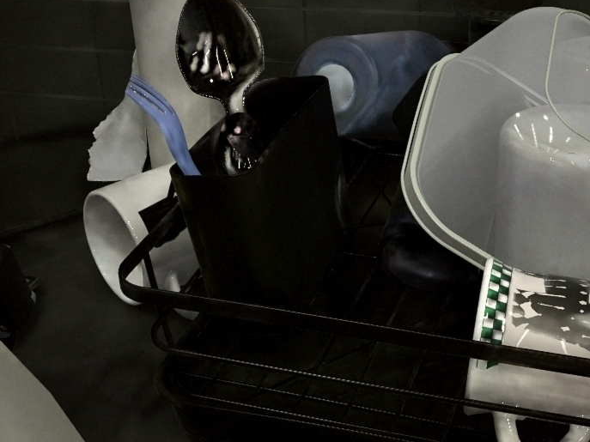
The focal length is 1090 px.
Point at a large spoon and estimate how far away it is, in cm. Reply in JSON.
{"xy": [215, 61], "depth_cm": 71.7}
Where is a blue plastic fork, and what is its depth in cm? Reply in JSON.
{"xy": [177, 142], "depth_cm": 61.2}
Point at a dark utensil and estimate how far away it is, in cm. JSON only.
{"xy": [231, 128], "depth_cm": 68.5}
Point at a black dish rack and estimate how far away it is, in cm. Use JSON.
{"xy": [170, 219], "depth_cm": 64.1}
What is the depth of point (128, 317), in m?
0.77
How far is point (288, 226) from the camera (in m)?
0.66
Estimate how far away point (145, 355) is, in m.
0.73
